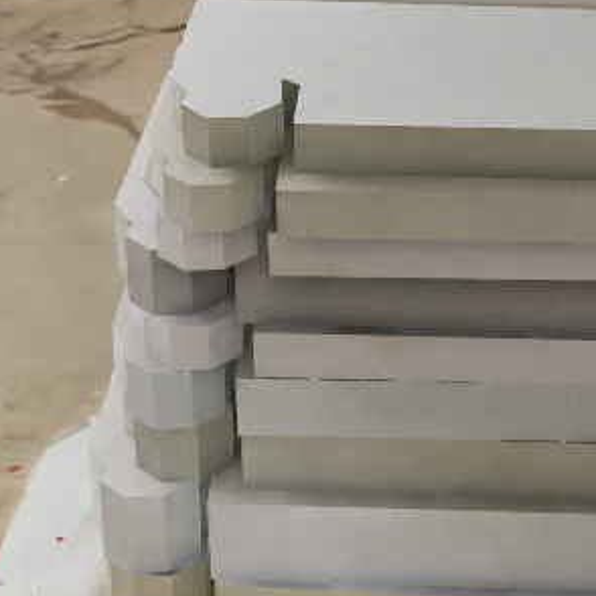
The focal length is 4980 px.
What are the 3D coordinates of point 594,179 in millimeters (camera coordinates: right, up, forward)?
(111, 44, 1864)

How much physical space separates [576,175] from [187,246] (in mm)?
151

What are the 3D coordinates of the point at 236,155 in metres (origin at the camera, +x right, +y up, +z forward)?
(-0.023, 0.054, 1.885)

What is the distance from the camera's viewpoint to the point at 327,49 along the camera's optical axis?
6.328 feet

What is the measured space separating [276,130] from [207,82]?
0.04 meters

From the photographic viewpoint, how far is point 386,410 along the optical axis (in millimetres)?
1917

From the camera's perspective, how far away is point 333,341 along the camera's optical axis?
1.91 metres

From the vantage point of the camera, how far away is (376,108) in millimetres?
1879

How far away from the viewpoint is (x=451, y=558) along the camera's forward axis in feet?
6.34

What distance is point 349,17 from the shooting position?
195.5cm

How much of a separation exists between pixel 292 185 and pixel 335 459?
0.12 metres

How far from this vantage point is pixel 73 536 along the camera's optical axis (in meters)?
2.08

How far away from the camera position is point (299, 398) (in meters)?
1.92

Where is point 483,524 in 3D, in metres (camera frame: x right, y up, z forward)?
(0.072, -0.087, 1.923)

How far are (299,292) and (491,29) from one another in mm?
131

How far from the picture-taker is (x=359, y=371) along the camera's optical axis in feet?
6.27

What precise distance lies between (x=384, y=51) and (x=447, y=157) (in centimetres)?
7.4

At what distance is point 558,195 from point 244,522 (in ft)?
0.62
